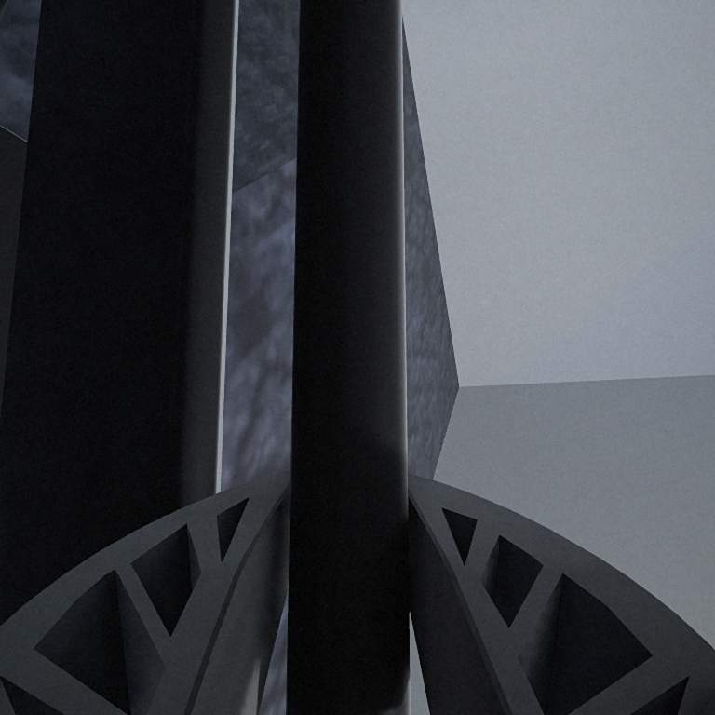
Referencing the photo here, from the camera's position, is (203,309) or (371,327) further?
(203,309)

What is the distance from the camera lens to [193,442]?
5.14 inches

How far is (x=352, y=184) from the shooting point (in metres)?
0.099

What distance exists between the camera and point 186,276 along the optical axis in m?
0.136

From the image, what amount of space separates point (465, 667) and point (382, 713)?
0.023 meters

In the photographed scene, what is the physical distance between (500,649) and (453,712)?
16mm

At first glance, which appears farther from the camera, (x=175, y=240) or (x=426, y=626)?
(x=175, y=240)

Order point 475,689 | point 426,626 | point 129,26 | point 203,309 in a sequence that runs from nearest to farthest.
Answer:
point 475,689
point 426,626
point 203,309
point 129,26

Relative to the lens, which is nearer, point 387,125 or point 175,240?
point 387,125

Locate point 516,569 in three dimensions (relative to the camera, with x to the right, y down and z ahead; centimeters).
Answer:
(2.0, 2.6, 8.5)

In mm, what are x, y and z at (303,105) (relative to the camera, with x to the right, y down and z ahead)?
(-8, -39, 105)

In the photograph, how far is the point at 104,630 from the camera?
7.7 cm

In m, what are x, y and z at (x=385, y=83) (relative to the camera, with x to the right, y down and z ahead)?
(0.004, -0.041, 0.104)

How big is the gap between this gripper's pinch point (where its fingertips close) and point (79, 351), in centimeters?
9.4

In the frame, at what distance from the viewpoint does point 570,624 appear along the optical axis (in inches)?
3.04

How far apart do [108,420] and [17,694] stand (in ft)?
0.324

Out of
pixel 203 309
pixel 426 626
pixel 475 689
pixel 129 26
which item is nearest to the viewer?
pixel 475 689

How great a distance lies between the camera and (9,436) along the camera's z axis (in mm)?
215

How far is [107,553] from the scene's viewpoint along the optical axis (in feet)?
0.266

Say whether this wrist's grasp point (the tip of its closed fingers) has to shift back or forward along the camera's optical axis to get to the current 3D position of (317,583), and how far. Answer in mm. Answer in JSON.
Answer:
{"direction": "back", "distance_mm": 30}

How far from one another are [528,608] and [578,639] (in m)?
0.010

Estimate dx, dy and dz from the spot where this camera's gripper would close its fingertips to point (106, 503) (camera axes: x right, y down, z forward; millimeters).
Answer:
(-53, 2, 30)

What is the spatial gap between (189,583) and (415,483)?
3.7 cm

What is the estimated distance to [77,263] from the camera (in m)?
0.185

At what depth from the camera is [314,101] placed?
0.338ft

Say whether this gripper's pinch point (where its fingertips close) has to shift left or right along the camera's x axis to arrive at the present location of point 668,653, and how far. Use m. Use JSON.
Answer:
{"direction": "right", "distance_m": 0.031}
